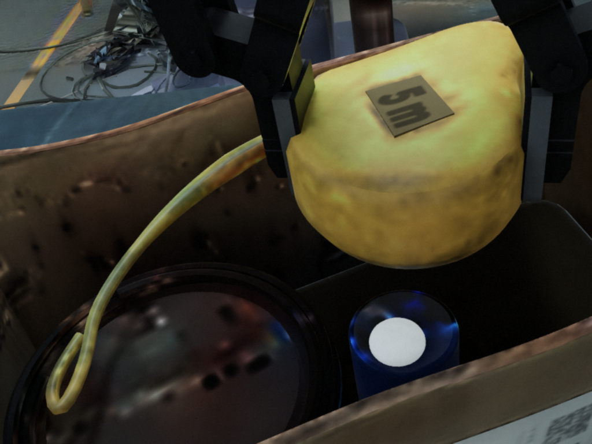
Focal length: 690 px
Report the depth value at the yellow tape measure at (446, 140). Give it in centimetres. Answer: 18.1 centimetres
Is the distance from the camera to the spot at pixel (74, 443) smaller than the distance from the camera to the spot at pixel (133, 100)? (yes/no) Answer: yes
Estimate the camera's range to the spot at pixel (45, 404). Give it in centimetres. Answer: 20.1 centimetres
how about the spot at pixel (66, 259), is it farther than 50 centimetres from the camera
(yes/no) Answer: no
